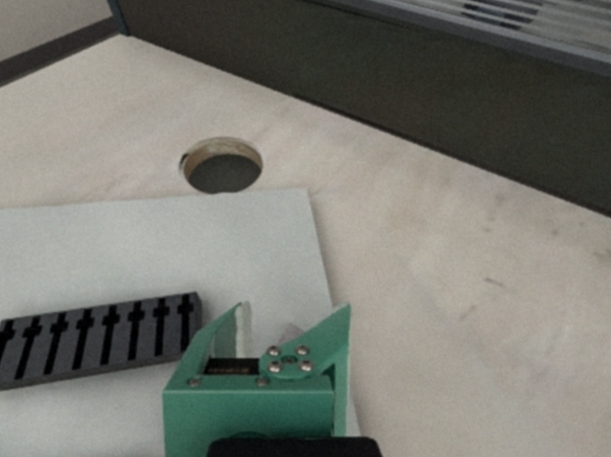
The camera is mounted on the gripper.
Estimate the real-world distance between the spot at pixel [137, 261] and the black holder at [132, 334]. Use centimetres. 6.3 cm.
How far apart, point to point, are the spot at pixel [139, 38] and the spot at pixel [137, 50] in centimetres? 3.7 cm.
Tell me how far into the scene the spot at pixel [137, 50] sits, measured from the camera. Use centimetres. 42.2 cm.
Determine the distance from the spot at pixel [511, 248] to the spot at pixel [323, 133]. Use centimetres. 21.4 cm.
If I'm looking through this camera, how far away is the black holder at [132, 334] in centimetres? 16.9 cm.
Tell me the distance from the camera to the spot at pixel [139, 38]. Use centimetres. 44.2 cm.
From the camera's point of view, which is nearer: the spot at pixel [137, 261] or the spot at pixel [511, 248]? The spot at pixel [137, 261].
